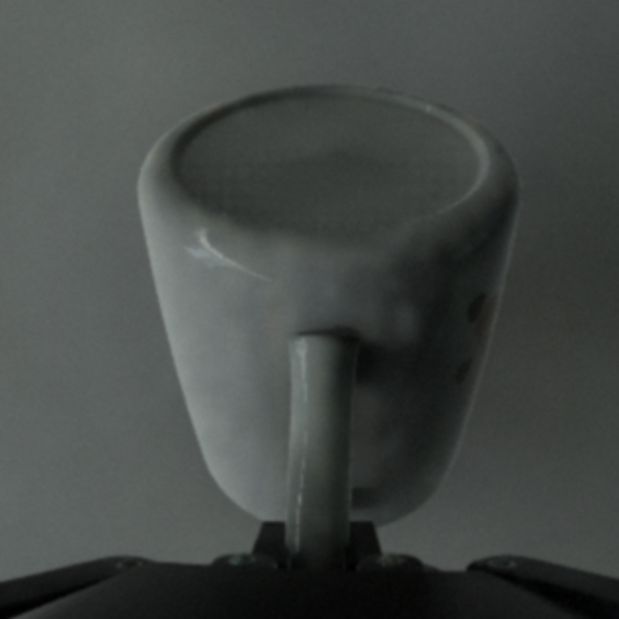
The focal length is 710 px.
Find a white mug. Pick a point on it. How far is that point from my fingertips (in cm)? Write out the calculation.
Where the fingertips would meet: at (318, 565), depth ≈ 16.3 cm
White mug: at (364, 346), depth ≈ 15.1 cm
Forward = object depth - fingertip depth = 15.1 - 16.3 = -1.2 cm
Right of the fingertips ≈ 1.0 cm
Down from the fingertips ≈ -5.1 cm
Total distance = √(forward² + right² + down²) = √((-1.2)² + 1.0² + (-5.1)²) = 5.3 cm
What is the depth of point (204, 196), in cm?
15.4
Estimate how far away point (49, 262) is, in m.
0.27
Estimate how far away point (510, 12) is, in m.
0.27
